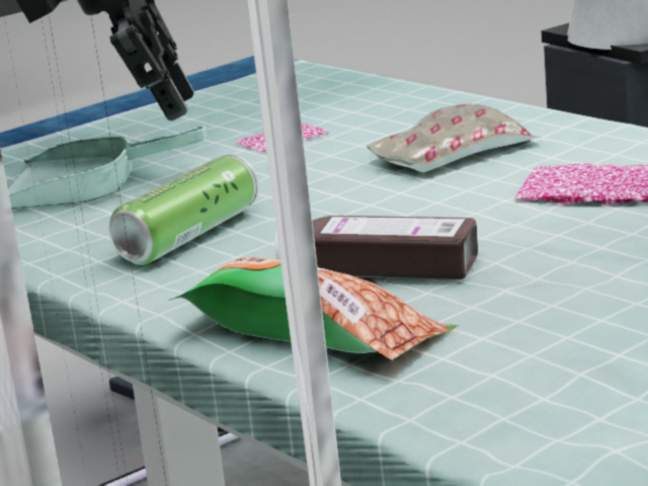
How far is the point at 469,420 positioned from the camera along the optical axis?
1089 millimetres

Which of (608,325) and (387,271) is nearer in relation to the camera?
(608,325)

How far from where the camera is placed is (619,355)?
1160 millimetres

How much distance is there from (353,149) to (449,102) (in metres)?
0.171

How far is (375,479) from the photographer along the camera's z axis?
110.0 centimetres

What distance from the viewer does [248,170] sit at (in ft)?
4.918

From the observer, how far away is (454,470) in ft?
3.388

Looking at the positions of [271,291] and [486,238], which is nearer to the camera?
[271,291]

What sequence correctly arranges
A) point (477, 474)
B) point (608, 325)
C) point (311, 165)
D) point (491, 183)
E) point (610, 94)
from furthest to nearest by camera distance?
point (610, 94) > point (311, 165) > point (491, 183) > point (608, 325) > point (477, 474)

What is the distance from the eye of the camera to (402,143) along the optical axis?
1.582 m

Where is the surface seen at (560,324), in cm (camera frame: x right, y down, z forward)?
(17.4, 6.0, 121.9)

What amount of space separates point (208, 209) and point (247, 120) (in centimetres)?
36.9

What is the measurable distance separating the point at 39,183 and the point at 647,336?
65.6 centimetres

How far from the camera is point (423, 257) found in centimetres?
130.9

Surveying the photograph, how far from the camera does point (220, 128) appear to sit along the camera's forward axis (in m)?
1.786

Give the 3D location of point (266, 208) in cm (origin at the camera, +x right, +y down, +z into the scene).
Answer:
(-5.3, -3.2, 152.5)

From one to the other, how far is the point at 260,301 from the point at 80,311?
0.668ft
